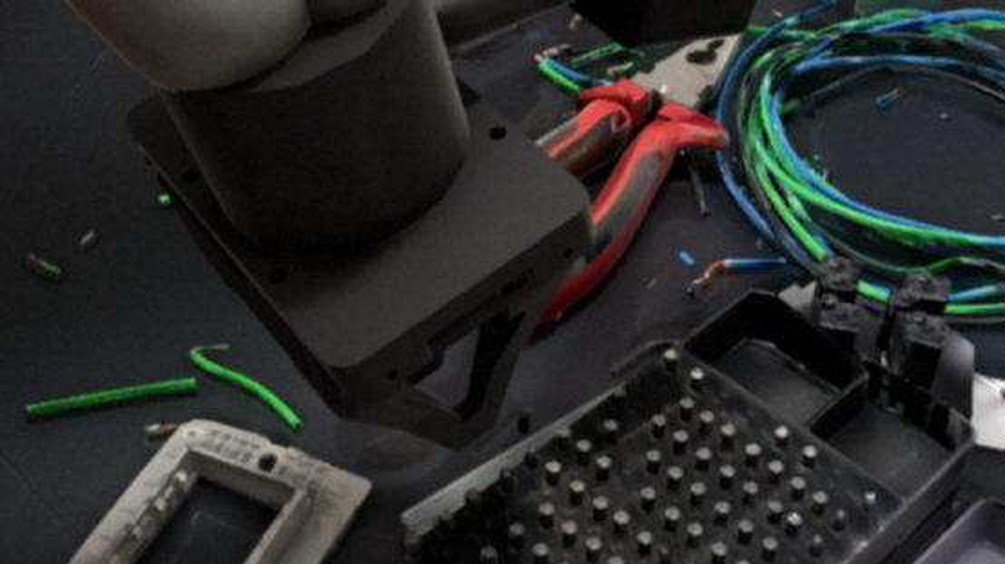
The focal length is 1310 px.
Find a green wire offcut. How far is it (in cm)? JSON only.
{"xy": [176, 388], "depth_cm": 43.9}
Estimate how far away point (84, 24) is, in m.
0.59
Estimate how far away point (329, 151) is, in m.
0.25
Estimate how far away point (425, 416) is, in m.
0.33
